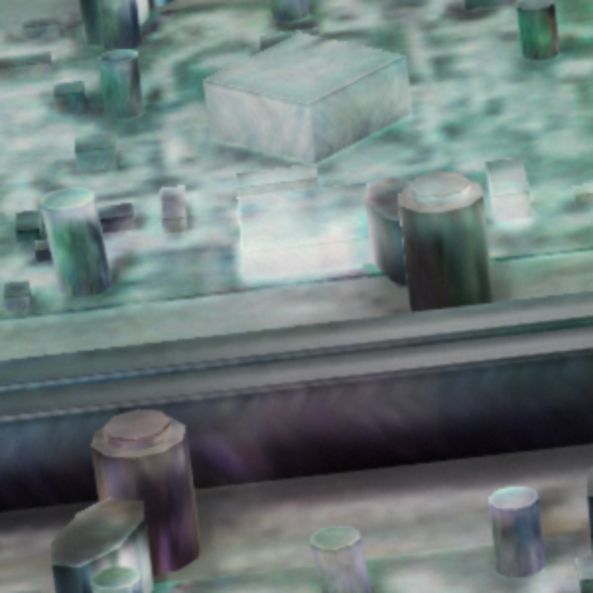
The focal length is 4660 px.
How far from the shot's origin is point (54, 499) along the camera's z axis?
50.4 centimetres

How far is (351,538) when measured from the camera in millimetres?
473

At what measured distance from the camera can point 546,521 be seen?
0.488m

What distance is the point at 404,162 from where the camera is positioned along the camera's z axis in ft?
1.902

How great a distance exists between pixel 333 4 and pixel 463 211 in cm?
11.0

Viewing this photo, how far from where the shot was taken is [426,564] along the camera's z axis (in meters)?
0.481

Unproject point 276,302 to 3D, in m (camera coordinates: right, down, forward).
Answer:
(-0.002, 0.001, 0.546)

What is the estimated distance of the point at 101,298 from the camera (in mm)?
551

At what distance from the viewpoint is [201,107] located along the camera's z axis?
0.605m

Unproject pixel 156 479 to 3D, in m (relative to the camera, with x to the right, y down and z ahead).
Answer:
(-0.014, 0.019, 0.483)

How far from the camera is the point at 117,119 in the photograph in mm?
604

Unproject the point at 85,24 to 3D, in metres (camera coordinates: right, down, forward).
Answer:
(-0.028, -0.037, 0.629)

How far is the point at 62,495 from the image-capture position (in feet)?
1.653
